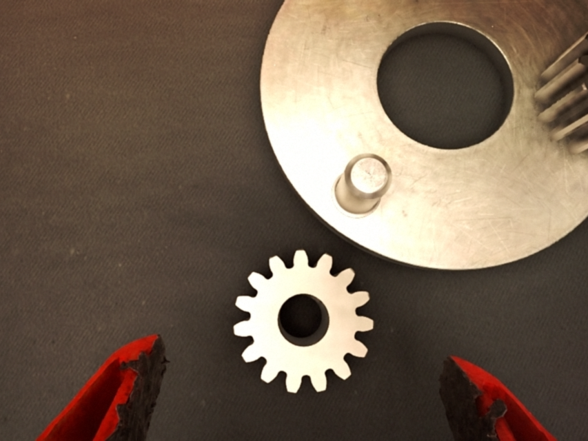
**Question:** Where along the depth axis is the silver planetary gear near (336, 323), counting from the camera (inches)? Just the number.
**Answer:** 5.2

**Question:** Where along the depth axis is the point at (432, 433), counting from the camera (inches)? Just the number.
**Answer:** 6.0

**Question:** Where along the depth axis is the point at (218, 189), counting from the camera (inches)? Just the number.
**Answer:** 6.5

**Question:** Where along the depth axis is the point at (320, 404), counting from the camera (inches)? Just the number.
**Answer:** 6.0

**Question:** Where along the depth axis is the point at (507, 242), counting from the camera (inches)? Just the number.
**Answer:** 6.1

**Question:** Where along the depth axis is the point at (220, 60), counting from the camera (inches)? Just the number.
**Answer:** 6.8

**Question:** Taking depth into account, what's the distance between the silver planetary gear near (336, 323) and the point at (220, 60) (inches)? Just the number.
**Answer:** 4.3

